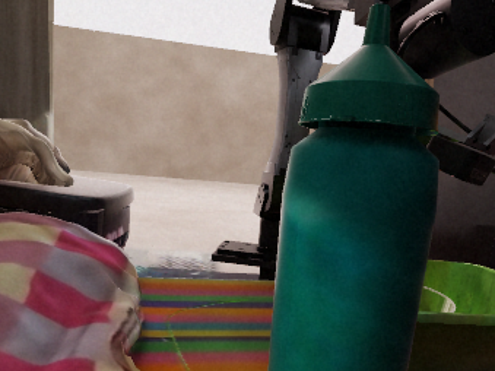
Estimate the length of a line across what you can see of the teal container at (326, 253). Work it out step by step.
Physical span ~ 8.8 cm
Opposite edges: (274, 295), (419, 309)
Apparent span = sqrt((419 - 274)**2 + (309 - 295)**2) = 146 px
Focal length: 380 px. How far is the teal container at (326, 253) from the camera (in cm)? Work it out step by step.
Depth = focal length * physical span / apparent span = 380 * 8.8 / 146 = 22.9 cm
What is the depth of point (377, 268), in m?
0.206
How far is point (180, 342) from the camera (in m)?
0.381
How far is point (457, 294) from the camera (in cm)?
49.4
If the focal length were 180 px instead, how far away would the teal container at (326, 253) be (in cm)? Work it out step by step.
Depth = focal length * physical span / apparent span = 180 * 8.8 / 146 = 10.8 cm
